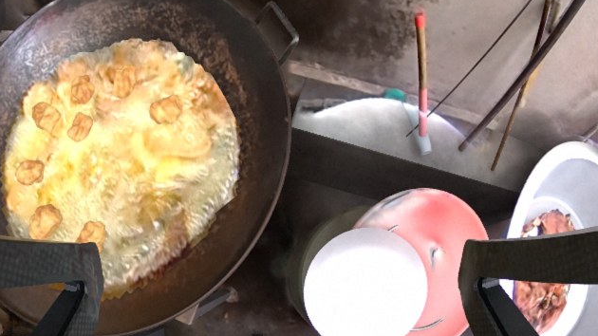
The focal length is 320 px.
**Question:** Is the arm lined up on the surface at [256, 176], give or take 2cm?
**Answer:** No.

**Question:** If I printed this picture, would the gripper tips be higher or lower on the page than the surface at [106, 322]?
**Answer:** Higher.

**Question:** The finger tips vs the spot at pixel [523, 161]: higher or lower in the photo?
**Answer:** Lower.

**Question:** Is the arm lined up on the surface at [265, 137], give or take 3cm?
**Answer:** Yes.

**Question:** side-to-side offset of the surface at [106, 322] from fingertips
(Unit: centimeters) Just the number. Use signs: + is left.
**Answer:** +22.7

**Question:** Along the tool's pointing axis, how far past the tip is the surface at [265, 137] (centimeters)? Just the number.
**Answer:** 41.6

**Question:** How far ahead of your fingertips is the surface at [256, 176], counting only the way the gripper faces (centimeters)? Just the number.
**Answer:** 39.1

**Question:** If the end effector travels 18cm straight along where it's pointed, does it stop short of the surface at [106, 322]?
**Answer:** Yes.

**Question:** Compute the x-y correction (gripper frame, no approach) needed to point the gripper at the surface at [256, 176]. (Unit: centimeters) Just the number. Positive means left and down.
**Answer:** [+2.4, +5.1]

